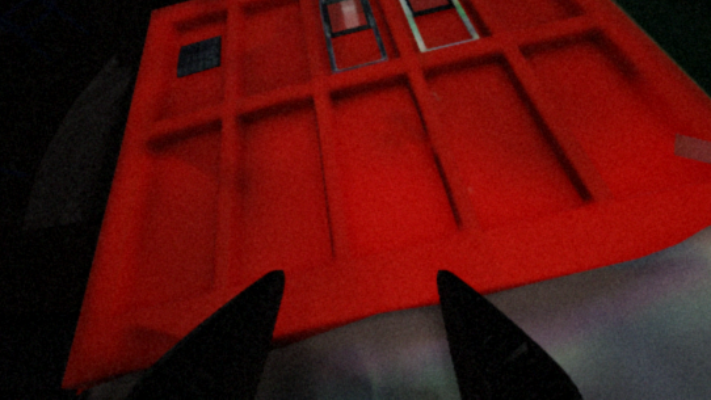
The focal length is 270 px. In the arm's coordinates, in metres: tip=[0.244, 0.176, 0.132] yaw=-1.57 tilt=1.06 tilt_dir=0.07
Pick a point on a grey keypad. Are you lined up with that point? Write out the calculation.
Grey keypad: pixel (198, 51)
Where the gripper would land, going straight down: (373, 269)
Gap right in the picture ≈ -0.199 m
Gap up in the picture ≈ 0.233 m
Picture right, in the arm's axes = (cos(yaw), sin(yaw)) = (cos(-1.57), sin(-1.57)) = (0.001, -1.000)
Picture up, in the arm's axes = (-sin(yaw), cos(yaw)) = (1.000, 0.001)
Move = gap right × picture right + gap up × picture up = -0.199 × (0.001, -1.000) + 0.233 × (1.000, 0.001) = (0.233, 0.199) m
Target = tip + move = (0.244, 0.176) + (0.233, 0.199) = (0.477, 0.375) m
Distance to move = √(0.233² + 0.199²) = 0.306 m
Lined up (within 0.02 m)? 0.306 ≥ 0.02, so no
